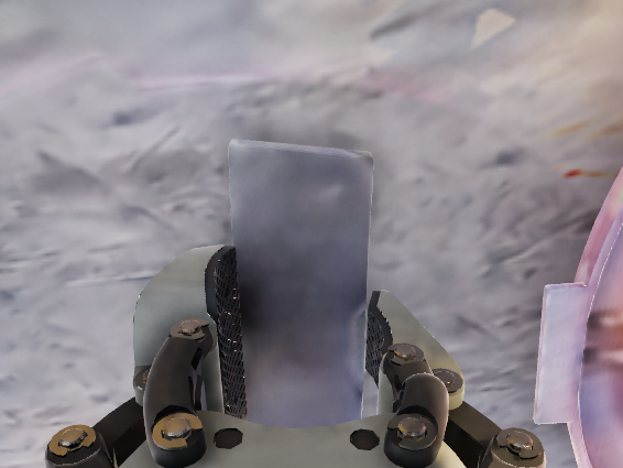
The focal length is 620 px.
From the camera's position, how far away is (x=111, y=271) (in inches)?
9.12

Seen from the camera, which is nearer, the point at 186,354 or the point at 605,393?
the point at 186,354

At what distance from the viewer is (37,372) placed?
0.25m

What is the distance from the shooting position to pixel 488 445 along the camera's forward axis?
13.4 cm

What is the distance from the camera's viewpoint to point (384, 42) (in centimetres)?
19.6

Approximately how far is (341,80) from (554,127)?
7.2cm

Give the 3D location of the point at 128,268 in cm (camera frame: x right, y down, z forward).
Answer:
(-6.8, 1.3, 23.1)

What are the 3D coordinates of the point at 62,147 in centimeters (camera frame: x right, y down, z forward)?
(-8.4, -2.9, 21.3)

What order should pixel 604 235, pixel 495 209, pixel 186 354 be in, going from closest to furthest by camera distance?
pixel 186 354, pixel 604 235, pixel 495 209

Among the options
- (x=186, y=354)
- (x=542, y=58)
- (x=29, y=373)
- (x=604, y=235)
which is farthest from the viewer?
(x=29, y=373)

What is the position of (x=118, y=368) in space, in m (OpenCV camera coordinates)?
(-0.078, 0.054, 0.249)

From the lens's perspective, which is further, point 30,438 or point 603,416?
point 30,438

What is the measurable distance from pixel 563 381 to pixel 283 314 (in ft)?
0.30

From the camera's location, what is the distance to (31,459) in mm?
270

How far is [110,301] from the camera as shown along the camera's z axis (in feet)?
0.78

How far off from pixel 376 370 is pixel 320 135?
0.08m

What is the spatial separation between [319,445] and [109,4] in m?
0.15

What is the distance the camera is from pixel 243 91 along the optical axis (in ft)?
0.67

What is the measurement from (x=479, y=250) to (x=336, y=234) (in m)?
0.07

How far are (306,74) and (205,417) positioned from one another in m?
0.12

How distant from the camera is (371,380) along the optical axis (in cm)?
24.9

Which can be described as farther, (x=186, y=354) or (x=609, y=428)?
(x=609, y=428)

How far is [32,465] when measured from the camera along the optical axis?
0.891 ft
